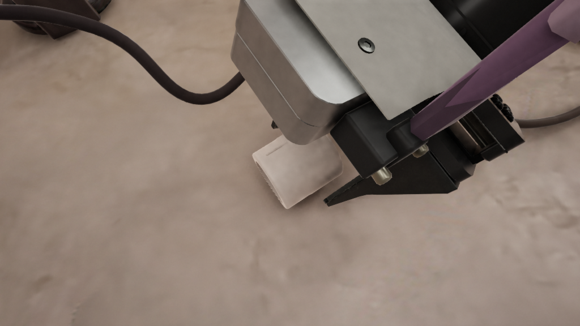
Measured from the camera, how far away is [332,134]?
0.087m

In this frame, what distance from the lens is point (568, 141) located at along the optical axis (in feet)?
0.693

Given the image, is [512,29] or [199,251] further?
[199,251]

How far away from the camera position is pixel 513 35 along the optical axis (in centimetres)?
5.0

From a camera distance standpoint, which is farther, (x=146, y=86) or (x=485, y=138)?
(x=146, y=86)

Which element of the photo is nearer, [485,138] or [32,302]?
[485,138]

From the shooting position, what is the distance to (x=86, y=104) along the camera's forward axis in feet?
0.809

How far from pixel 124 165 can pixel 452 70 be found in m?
0.220

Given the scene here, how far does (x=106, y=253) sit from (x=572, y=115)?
1.089 feet

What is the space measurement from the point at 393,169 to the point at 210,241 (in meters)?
0.129

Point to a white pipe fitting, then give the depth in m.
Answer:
(316, 159), 0.175 m

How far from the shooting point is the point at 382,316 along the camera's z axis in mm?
179

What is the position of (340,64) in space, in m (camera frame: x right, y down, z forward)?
(0.013, -0.025, 0.078)

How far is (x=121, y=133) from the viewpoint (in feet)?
0.770

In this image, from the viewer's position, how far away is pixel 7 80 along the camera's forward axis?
0.855 feet

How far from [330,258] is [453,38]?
141 millimetres

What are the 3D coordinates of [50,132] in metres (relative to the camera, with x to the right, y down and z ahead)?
(-0.190, -0.024, 0.239)

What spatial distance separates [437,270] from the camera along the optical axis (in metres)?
0.186
